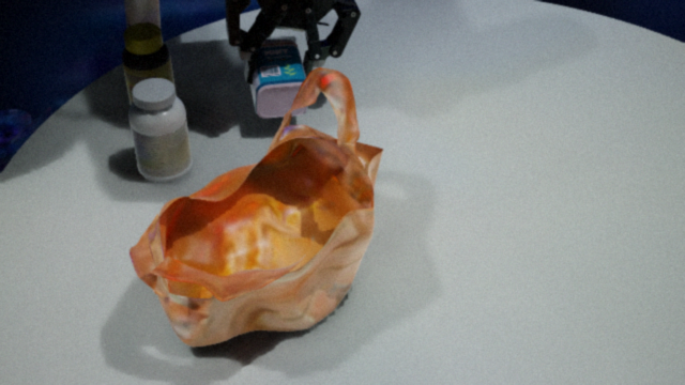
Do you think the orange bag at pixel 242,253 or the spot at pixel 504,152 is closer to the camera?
the orange bag at pixel 242,253
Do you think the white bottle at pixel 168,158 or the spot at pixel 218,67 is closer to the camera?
the white bottle at pixel 168,158
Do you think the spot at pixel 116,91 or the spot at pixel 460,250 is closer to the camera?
the spot at pixel 460,250
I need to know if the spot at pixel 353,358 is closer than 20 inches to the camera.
nope
